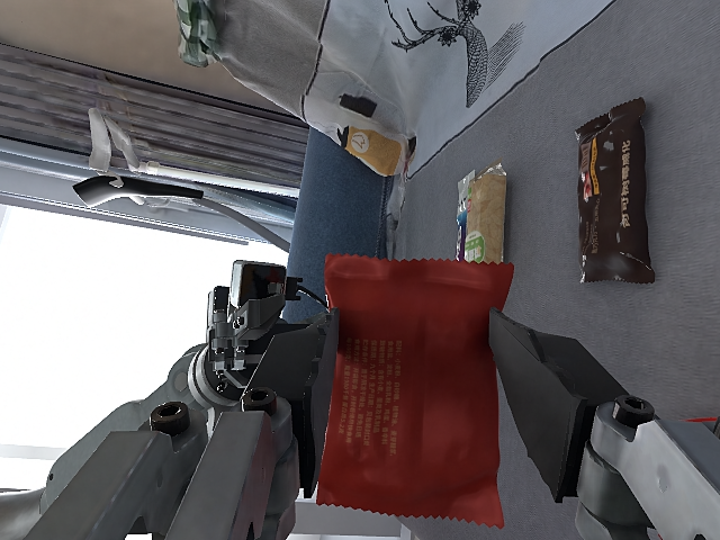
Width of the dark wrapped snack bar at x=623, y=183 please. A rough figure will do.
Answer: 5 cm
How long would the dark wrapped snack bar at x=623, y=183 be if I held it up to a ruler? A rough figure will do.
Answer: 12 cm
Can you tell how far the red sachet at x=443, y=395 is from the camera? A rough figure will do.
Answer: 13 cm
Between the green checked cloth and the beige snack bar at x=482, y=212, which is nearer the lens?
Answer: The beige snack bar
